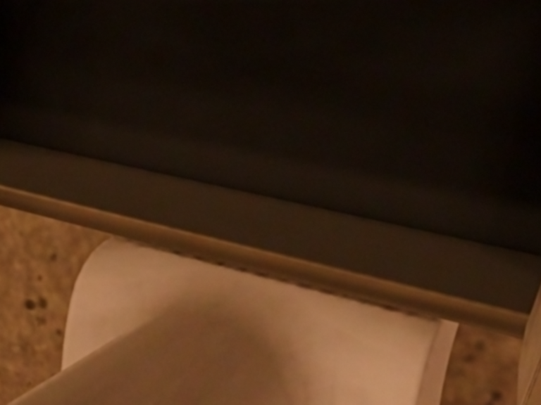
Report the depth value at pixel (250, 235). Around 43.4 cm.
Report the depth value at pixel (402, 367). Around 61.0 cm.
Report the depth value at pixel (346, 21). Around 51.8 cm.
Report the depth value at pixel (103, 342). Around 69.0 cm.
